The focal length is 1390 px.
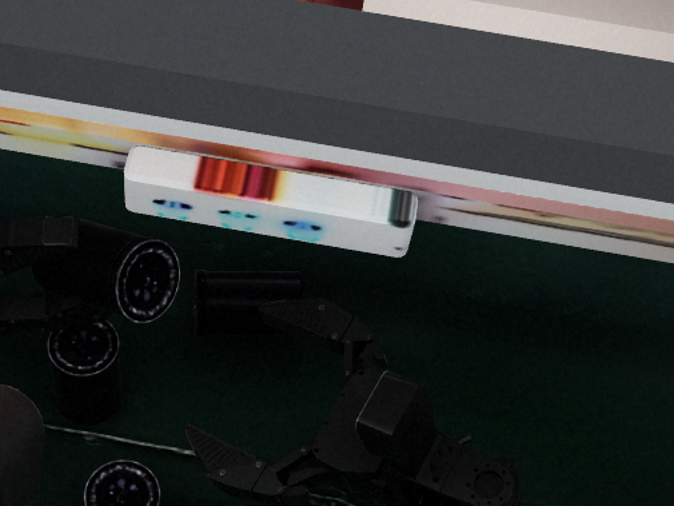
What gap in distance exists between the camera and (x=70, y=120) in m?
0.793

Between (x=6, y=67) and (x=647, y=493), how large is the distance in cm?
95.3

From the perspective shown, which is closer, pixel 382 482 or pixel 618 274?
pixel 382 482

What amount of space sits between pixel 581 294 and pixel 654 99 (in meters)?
0.941

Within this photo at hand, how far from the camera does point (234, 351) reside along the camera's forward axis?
1317 millimetres

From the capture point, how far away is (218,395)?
1.290 m

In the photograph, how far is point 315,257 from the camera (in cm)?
138.5

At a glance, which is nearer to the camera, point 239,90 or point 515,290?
point 239,90

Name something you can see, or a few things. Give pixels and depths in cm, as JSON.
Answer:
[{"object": "black cylinder", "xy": [143, 293], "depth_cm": 100.1}]

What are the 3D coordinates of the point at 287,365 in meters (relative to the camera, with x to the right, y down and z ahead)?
(-0.047, 0.106, 1.316)

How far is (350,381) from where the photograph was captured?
40.79 inches

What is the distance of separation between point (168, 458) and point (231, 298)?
0.156 metres

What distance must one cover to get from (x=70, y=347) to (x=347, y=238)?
1.499 feet

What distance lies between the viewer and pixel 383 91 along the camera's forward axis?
1.498 feet

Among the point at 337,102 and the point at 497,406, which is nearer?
the point at 337,102

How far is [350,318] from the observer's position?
1.080 meters

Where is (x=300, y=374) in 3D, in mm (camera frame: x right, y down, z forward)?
(-34, 114, 1312)

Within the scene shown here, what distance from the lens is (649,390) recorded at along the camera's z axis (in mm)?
1342
